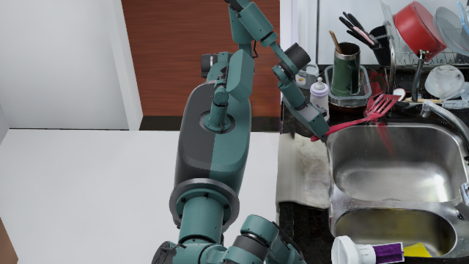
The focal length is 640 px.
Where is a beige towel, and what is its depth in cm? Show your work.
Location: (294, 160)
Opposite edges: (277, 173), (330, 173)
Size in the image = 330 - 277 = 53 px
Real size ≈ 16.4 cm
Depth = focal length × real size / size in the image = 640 × 16.4 / 53 = 198.0 cm
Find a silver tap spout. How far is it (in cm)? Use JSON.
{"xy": [443, 114], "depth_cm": 171.5}
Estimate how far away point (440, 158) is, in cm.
218.9
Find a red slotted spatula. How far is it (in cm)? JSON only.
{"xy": [396, 97], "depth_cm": 195.2}
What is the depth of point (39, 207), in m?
3.19
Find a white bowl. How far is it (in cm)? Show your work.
Location: (440, 87)
Opposite edges: (425, 88), (460, 71)
Size in the image = √((460 - 425)² + (88 - 71)²) = 39 px
Real size ≈ 12.7 cm
Depth = focal length × real size / size in the image = 640 × 12.7 / 39 = 208.4 cm
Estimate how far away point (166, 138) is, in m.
3.54
